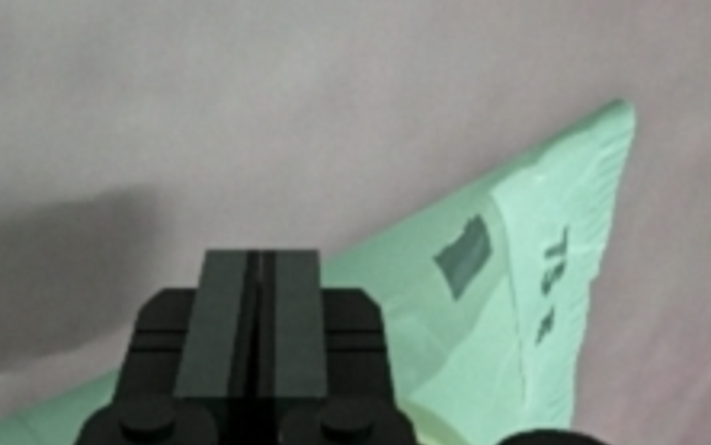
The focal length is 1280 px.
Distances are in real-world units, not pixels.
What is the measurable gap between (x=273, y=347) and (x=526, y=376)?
0.111 metres

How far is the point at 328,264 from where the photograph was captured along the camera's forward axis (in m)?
0.199

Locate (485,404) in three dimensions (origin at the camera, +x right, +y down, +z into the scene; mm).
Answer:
(21, 30, 213)

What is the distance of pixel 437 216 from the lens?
0.210 metres

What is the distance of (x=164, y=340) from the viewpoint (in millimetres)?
139

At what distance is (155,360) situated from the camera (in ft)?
0.442

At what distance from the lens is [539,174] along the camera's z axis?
22.1cm

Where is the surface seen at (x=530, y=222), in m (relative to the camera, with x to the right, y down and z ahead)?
(0.030, 0.000, 0.222)

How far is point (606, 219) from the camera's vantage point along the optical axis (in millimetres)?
245

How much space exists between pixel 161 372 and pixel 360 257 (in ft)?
0.239

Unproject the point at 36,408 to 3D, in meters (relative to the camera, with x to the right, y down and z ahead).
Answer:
(-0.043, 0.025, 0.171)

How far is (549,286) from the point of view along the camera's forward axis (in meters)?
0.237

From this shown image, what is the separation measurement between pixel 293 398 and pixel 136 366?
0.021 meters

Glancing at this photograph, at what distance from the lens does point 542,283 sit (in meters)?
0.234

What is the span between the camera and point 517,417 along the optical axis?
0.223m

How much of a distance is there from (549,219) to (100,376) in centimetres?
8.9
